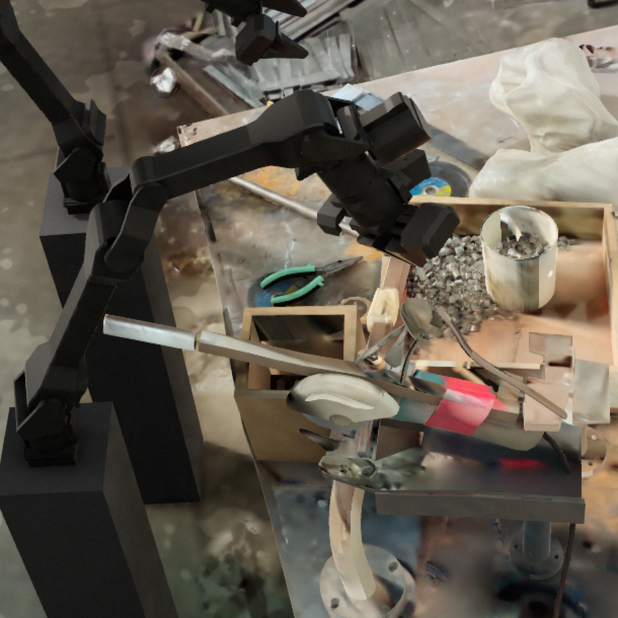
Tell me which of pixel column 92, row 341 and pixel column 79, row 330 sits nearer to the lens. Pixel column 79, row 330.
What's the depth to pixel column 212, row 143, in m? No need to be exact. 1.5 m.
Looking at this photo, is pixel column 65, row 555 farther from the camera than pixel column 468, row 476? Yes.
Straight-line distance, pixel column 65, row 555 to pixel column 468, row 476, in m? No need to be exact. 0.6 m.
